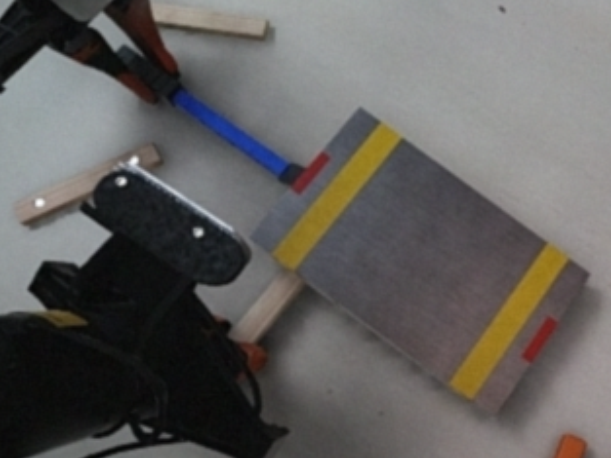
Input: The grey slab at <444, 291> from the plain wooden stick at <285, 293>, distance?
Output: Close to 4.4 in.
Input: How do the grey slab at <444, 291> and the spot at pixel <317, 59> compare, which is closer to the camera?
Output: The nearer one is the grey slab at <444, 291>.
Input: Does the spot at pixel <323, 244> appear closer to the camera than the spot at pixel <293, 121> in this picture?
Output: Yes.
Input: How far is the spot at pixel <487, 106> to the spot at pixel <55, 190>?
Output: It comes to 13.1 in.
Input: Where along the depth axis is the plain wooden stick at <285, 293>, counting from the camera?
Output: About 15.6 in.
Input: In terms of distance to the camera, which is greater: the spot at pixel <487, 106> or the spot at pixel <533, 275>?
Output: The spot at pixel <487, 106>.
Input: camera to the spot at pixel <55, 190> distance pls
Output: Estimated at 18.8 in.
Input: From where this photo was taken, how far away is the spot at pixel <375, 316>?
Output: Somewhere near 14.1 in.
